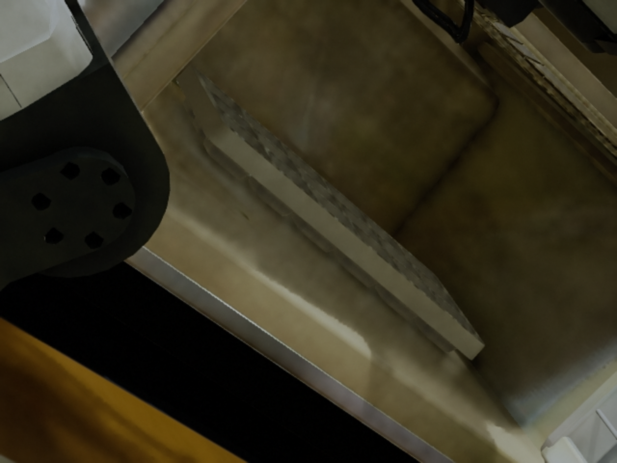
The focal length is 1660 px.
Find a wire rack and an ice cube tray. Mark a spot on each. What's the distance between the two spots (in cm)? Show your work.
Wire rack: at (530, 69), depth ≈ 103.8 cm
Ice cube tray: at (235, 132), depth ≈ 99.1 cm
Offset across the image ≈ 18.7 cm
Depth offset = 103.8 - 99.1 = 4.7 cm
Straight-line distance = √(offset across the image² + depth offset²) = √(18.7² + 4.7²) = 19.3 cm
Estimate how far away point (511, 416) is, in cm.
108.9
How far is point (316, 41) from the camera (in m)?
1.153
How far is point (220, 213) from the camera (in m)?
0.889
